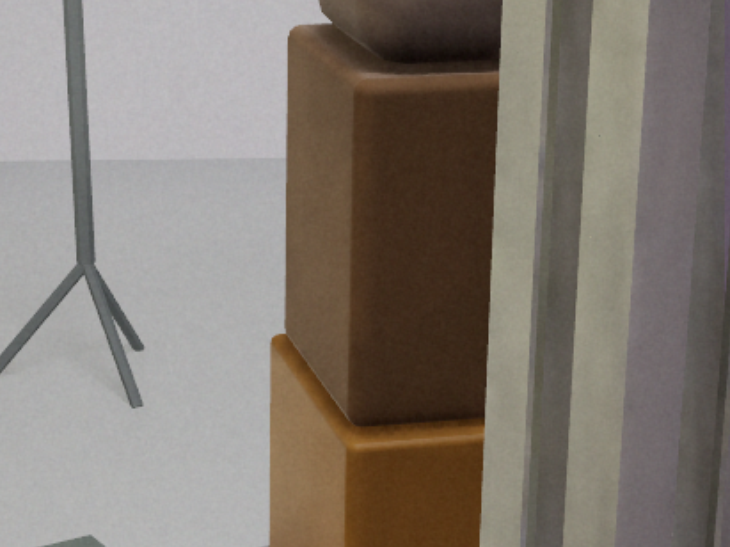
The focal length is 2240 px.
Prompt: Pixel column 373, row 512 and pixel column 723, row 199: which one is nearer to the camera?
Response: pixel column 723, row 199

Prompt: Is the camera closer to pixel column 423, row 23 than to pixel column 519, row 391?
Response: nope

Prompt: How much distance separates the camera from pixel column 640, row 341?
Response: 11.6 inches

Prompt: Estimate, in the real 3D scene, the distance from pixel column 604, row 198 to pixel column 373, row 512.
Response: 6.3 inches

Prompt: For this image, is pixel column 604, row 198 less than 21 inches away from the camera?
Response: yep

Prompt: For this image, determine the depth of pixel column 595, row 460.
Response: 11.9 inches

